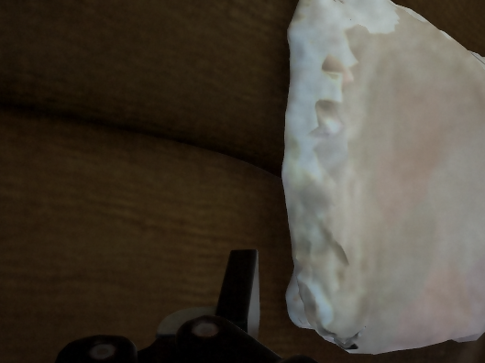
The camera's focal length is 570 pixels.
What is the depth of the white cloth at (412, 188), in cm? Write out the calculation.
Actual span ≈ 12.5 cm
Edge pixels: (406, 349), (419, 14)
Apparent span = √((419 − 406)² + (349 − 14)²) = 335 px
Depth = focal length × actual span ÷ apparent span = 570 × 12.5 ÷ 335 = 21.3 cm
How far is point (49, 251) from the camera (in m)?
0.167
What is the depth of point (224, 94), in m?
0.202
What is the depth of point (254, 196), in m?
0.221
